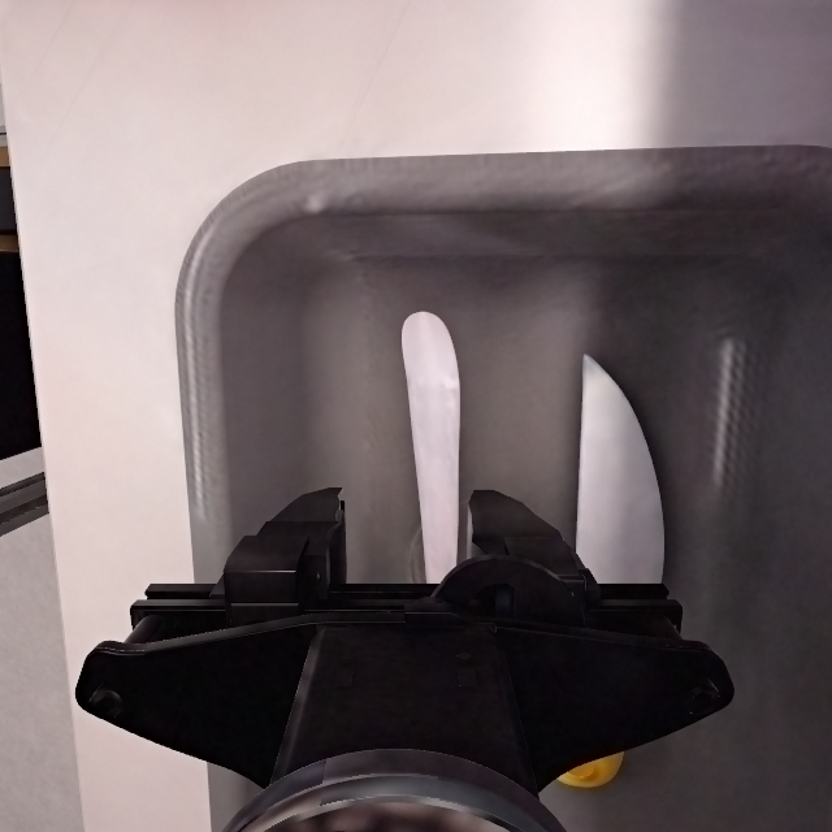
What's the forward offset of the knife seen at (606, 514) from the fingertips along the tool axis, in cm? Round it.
Roughly 4 cm.
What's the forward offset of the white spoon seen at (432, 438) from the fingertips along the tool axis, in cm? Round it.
Roughly 5 cm.
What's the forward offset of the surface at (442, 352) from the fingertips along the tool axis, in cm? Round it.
Roughly 5 cm.
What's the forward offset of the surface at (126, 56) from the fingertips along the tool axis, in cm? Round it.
Roughly 2 cm.
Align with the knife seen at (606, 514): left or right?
The knife seen at (606, 514)? right.
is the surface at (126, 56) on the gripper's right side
Nope
